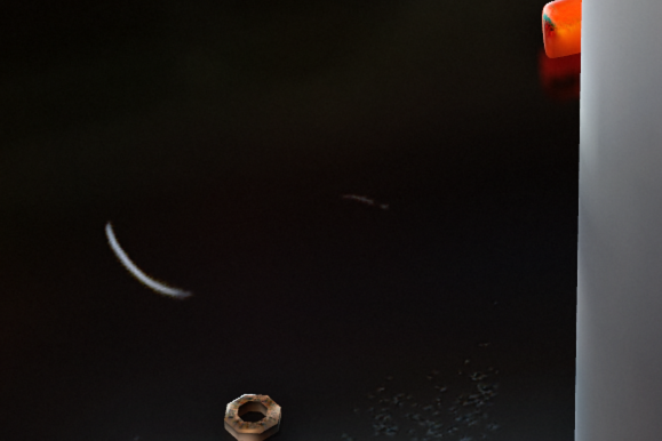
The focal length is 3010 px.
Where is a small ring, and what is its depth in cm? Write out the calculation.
Position in the image: (264, 429)
Edges: (225, 417), (280, 417)
Size in pixels = 280 - 225 = 55 px
Physical size ≈ 1.1 cm
Distance = focal length × physical size / size in pixels = 3010 × 1.1 / 55 = 60.2 cm
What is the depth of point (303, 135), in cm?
68.8
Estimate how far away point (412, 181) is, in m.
0.676
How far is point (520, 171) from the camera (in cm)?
67.8
